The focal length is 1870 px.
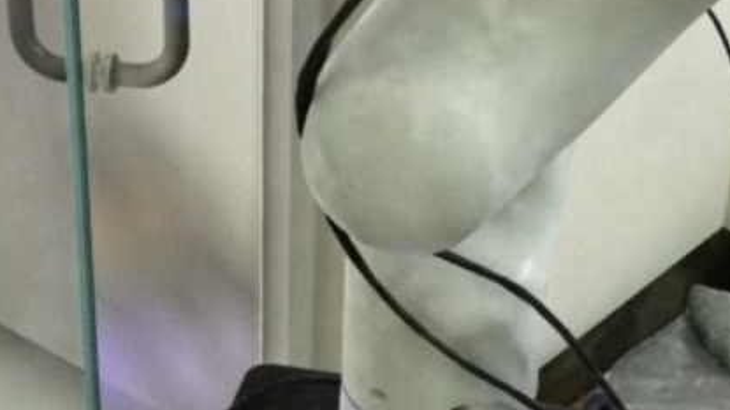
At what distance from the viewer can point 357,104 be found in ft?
2.740

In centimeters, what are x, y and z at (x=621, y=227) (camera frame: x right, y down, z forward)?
(35.6, 3.2, 257.3)

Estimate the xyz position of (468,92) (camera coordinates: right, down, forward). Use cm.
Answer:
(4.6, -5.0, 83.2)

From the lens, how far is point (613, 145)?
2461 mm

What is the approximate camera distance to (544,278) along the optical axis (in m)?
0.982

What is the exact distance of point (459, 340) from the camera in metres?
0.961

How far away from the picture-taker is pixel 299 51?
2.142 meters

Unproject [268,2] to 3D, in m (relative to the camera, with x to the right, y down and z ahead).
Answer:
(-0.110, -0.231, 2.147)

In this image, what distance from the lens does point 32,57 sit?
55.27 inches

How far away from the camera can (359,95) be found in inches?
32.90

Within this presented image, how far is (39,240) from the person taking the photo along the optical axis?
8.608 ft

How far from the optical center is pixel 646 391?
2.640 meters

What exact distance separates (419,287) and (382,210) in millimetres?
127
